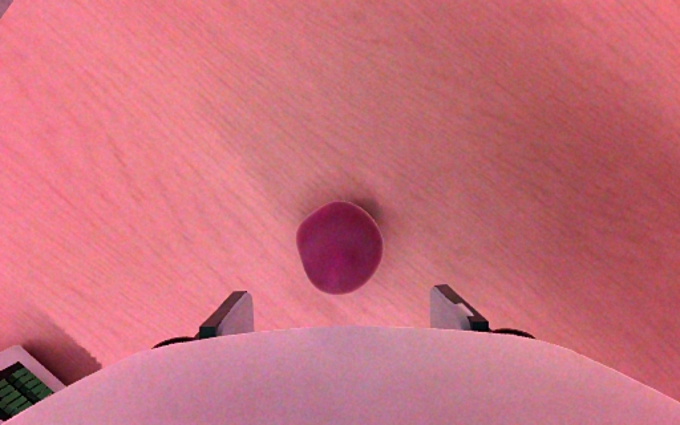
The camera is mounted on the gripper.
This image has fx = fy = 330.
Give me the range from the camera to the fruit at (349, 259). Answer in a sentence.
The z-distance from the camera to the fruit at (349, 259) is 17.8 cm.
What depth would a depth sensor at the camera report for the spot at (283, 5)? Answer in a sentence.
The z-distance from the camera to the spot at (283, 5) is 21.7 cm.
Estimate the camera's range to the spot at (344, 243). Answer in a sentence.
Measured from the camera, the spot at (344, 243) is 17.8 cm away.
